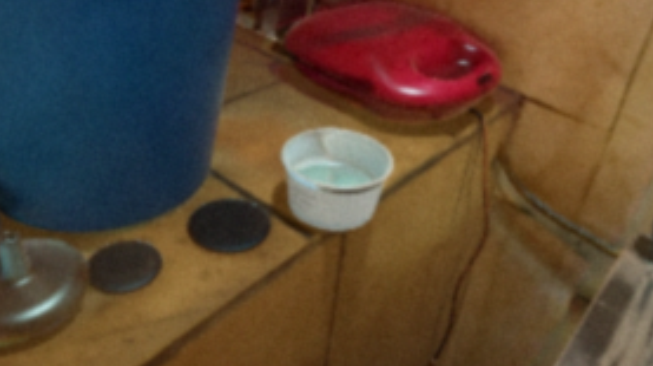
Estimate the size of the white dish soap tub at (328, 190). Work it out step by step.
Real size ≈ 8.6 cm
Endpoints: (288, 179), (383, 179)
Size in pixels = 383 − 288 = 95 px
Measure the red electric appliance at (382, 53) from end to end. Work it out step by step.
Real size ≈ 24.9 cm
Endpoints: (309, 16), (478, 101)
Size in pixels = √((478 − 309)² + (101 − 16)²) = 189 px
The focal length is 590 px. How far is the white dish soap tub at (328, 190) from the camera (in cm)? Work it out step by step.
Depth = focal length × real size / size in pixels = 590 × 8.6 / 95 = 53.4 cm
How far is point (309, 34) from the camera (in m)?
0.768
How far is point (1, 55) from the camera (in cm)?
40.9
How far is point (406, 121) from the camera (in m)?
0.709
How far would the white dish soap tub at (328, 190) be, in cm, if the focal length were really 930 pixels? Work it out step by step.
Depth = focal length × real size / size in pixels = 930 × 8.6 / 95 = 84.2 cm
